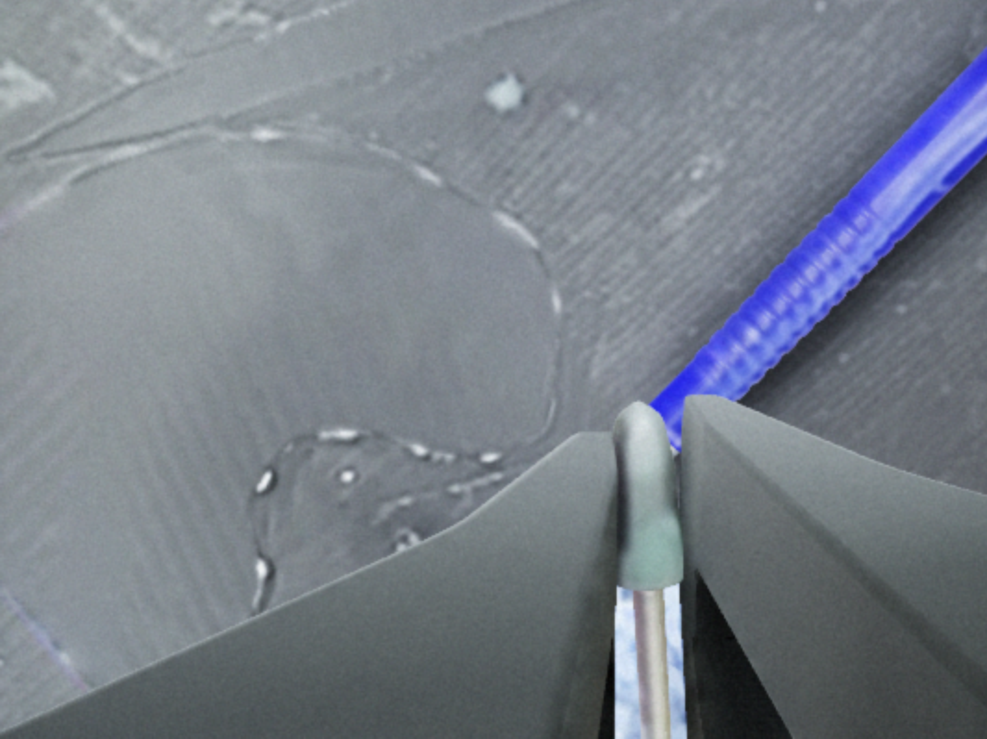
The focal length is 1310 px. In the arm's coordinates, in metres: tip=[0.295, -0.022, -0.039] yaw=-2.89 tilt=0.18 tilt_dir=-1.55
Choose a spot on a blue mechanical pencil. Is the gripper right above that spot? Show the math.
Blue mechanical pencil: pixel (852, 243)
Spot straight below the gripper: (607, 311)
Offset right in the image ~ 0.026 m
Offset up in the image ~ 0.009 m
Image right, in the arm's axes = (cos(yaw), sin(yaw)) = (cos(-2.89), sin(-2.89)) = (-0.969, -0.249)
Image up, in the arm's axes = (-sin(yaw), cos(yaw)) = (0.249, -0.969)
Move = offset right * image right + offset up * image up = 0.026 * (-0.969, -0.249) + 0.009 * (0.249, -0.969) = (-0.023, -0.015) m
New position = tip + move = (0.295, -0.022) + (-0.023, -0.015) = (0.272, -0.037) m
Distance to move = sqrt((-0.023)**2 + (-0.015)**2) = 0.027 m
Lined up (within 0.02 m)? 0.027 >= 0.02, so no
